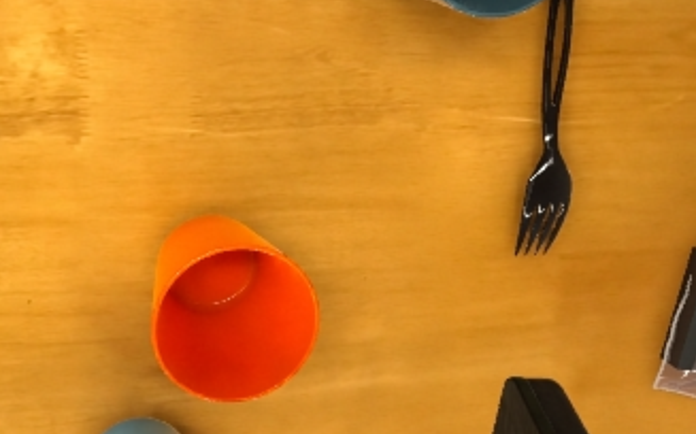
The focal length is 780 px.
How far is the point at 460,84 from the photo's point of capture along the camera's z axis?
439mm

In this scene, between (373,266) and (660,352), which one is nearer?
(373,266)

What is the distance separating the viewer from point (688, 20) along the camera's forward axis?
1.551 ft

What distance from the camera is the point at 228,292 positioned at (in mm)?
428

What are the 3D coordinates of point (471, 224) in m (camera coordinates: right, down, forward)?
(0.069, 0.004, 0.467)

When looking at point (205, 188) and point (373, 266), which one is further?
point (373, 266)

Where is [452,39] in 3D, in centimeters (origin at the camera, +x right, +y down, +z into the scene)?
(5.4, -9.5, 43.0)

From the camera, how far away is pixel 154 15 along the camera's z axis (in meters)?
0.375

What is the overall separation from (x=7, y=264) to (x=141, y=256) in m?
0.070

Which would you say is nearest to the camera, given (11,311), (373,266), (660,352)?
(11,311)

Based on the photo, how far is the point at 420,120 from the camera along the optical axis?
17.23 inches

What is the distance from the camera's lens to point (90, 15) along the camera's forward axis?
1.198 ft

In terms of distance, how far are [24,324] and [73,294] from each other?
0.031 meters

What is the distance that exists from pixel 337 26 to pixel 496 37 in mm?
91

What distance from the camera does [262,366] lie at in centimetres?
37.5

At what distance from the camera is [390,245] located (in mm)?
454

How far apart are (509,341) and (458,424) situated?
6.1 cm
